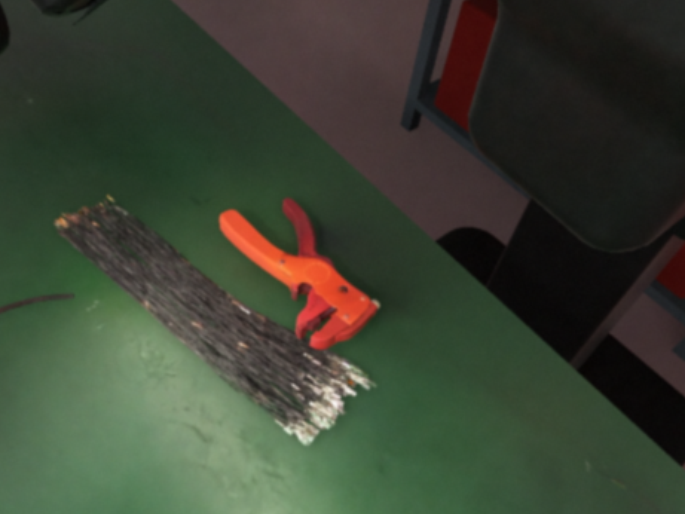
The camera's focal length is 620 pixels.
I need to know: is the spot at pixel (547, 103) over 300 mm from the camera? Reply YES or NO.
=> YES
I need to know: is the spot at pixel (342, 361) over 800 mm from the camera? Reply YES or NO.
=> NO
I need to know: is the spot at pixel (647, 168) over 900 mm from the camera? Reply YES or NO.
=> NO
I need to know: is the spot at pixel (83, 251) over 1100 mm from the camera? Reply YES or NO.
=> NO
